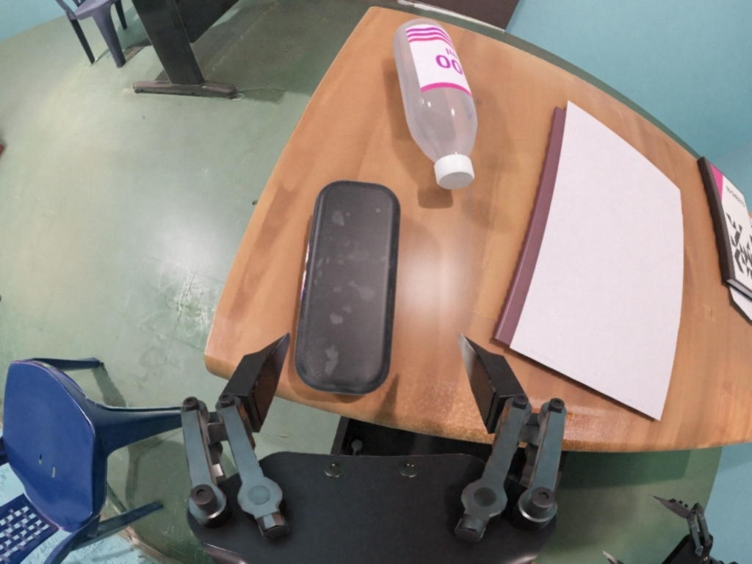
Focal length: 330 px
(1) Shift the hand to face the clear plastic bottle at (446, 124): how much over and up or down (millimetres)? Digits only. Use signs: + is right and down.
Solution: 55, -117
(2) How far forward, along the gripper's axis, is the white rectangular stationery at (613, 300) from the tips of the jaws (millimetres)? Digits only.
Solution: 83
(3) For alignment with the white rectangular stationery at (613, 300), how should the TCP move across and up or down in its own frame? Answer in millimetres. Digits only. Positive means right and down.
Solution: 229, 23
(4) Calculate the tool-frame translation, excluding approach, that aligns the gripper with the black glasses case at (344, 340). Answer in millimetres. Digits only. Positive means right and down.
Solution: -19, 19
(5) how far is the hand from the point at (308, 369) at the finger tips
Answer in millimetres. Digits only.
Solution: 54
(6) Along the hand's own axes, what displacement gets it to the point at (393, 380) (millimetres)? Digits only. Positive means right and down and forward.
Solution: 14, 64, 41
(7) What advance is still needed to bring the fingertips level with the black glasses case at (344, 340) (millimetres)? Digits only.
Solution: 24
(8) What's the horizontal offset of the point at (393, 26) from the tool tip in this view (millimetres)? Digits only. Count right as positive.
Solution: 24
